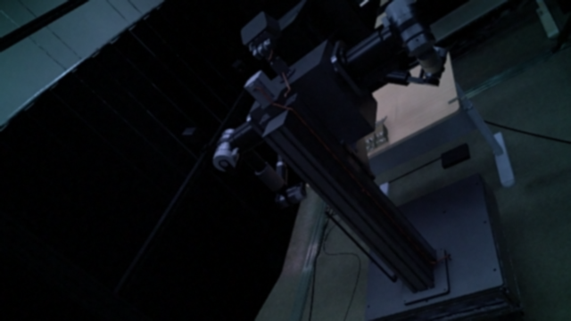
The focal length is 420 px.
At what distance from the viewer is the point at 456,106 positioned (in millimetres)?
1704

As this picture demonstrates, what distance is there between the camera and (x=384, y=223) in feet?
4.404

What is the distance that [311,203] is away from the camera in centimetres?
327.0

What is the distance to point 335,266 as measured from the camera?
2528 millimetres

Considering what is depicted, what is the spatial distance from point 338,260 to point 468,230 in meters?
1.142

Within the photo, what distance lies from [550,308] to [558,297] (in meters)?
0.053

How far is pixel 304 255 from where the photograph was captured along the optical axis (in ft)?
9.281

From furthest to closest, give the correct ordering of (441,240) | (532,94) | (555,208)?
(532,94)
(555,208)
(441,240)

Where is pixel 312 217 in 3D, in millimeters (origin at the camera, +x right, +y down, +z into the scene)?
(200, 416, 3116)

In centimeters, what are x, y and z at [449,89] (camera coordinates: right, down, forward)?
(70.7, -30.6, 183.5)

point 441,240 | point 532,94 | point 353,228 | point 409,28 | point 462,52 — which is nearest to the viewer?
point 409,28

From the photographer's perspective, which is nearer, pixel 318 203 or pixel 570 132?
pixel 570 132

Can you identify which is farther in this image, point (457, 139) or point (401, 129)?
point (457, 139)

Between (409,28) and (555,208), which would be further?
(555,208)

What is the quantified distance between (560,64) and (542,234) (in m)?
1.215

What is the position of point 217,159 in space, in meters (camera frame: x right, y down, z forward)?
(-0.249, -0.005, 1.548)

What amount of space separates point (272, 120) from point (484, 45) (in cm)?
260.9

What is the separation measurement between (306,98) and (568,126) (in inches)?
59.89

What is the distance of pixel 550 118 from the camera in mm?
2193

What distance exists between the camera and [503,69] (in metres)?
2.802

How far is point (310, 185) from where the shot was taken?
1.252 meters

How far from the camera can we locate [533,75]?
2536 millimetres

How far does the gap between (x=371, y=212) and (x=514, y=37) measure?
2.386 m
